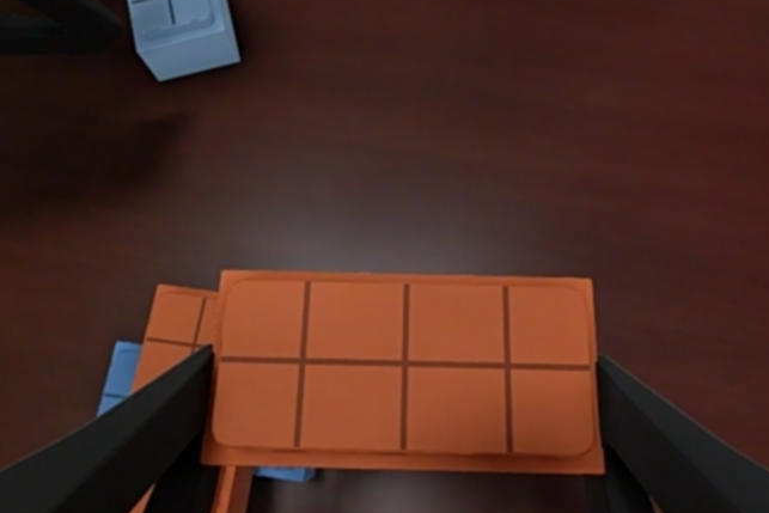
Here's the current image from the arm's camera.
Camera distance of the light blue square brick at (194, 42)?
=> 21 centimeters.
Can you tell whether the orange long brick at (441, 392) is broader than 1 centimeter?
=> Yes.
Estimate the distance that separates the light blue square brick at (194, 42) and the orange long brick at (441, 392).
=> 17 centimeters.
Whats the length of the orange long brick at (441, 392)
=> 6 centimeters.
